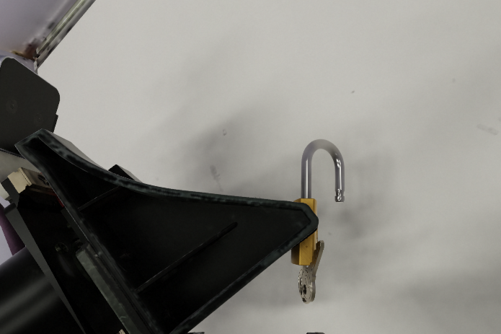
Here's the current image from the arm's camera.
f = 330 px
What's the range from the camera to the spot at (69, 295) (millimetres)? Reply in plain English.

Looks like 134 millimeters.

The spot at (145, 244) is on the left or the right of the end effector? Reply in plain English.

Confirmed: left.

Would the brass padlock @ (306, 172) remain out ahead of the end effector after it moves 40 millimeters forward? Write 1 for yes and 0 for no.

1

